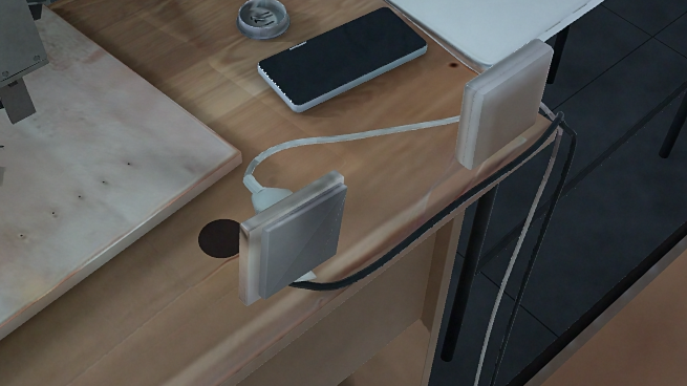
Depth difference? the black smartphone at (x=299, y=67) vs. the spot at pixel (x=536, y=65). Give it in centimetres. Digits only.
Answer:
20.5
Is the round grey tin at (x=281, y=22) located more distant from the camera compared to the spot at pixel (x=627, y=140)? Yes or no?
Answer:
no
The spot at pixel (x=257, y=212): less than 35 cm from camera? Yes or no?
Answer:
no
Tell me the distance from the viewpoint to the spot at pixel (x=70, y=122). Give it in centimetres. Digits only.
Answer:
89.7
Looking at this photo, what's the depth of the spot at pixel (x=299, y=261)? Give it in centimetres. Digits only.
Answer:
69.3
